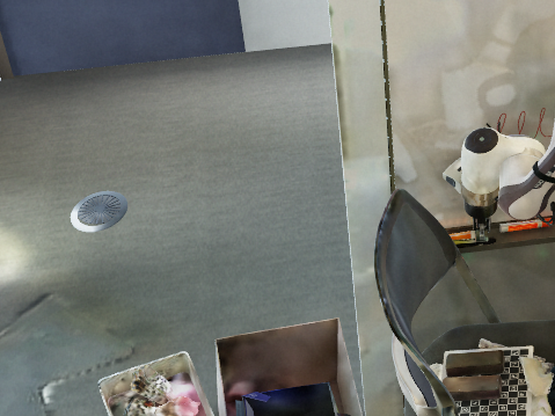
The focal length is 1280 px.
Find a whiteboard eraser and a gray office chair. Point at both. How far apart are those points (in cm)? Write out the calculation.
Whiteboard eraser: pixel (484, 363), depth ≈ 278.9 cm
Gray office chair: pixel (399, 272), depth ≈ 261.3 cm
Difference in the image plane ≈ 26.3 cm
Depth difference = 278.9 - 261.3 = 17.6 cm
Total distance = sqrt(difference in the image plane^2 + depth difference^2) = sqrt(26.3^2 + 17.6^2) = 31.6 cm
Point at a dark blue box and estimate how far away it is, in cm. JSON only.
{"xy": [299, 413], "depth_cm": 356.4}
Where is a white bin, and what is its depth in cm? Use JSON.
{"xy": [168, 407], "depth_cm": 363.1}
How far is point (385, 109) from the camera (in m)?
2.73
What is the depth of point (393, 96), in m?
2.71
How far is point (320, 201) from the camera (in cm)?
455.9
